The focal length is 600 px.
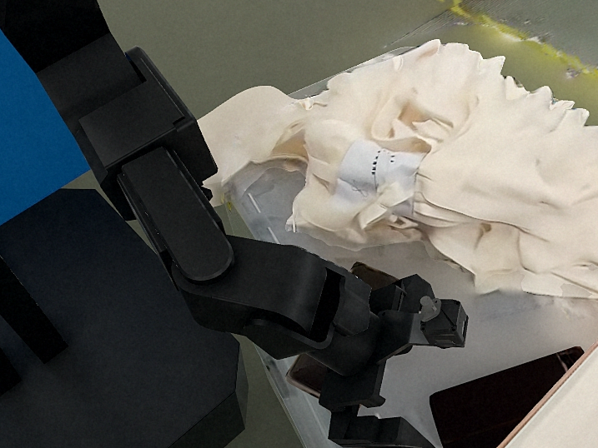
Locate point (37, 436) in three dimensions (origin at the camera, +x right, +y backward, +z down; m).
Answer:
(-0.427, -0.949, 0.348)

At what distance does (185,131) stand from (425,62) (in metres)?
0.37

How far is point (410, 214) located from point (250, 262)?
0.23m

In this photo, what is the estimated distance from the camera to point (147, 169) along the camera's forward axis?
507 millimetres

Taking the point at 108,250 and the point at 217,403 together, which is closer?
the point at 217,403

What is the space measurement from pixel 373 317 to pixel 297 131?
280 mm

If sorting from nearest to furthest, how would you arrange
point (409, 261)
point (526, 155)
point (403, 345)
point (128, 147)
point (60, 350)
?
1. point (403, 345)
2. point (128, 147)
3. point (526, 155)
4. point (409, 261)
5. point (60, 350)

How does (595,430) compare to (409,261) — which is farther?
(409,261)

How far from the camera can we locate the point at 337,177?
63.3 centimetres

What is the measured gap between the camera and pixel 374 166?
0.60 meters

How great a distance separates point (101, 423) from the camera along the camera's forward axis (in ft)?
3.16

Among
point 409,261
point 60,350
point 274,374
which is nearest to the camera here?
point 409,261

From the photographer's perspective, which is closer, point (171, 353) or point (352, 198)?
point (352, 198)

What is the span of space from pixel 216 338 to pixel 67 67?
60.0cm

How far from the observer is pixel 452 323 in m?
0.42

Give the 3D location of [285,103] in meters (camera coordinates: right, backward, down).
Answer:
(-0.016, -0.692, -0.138)

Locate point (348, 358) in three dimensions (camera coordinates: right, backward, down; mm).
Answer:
(38, -468, 104)

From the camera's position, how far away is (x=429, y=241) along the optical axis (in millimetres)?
664

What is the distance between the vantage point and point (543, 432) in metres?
0.45

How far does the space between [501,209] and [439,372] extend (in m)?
0.17

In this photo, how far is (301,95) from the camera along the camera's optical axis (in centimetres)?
84.8

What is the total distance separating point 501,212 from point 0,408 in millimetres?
857

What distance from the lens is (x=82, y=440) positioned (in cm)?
94.6
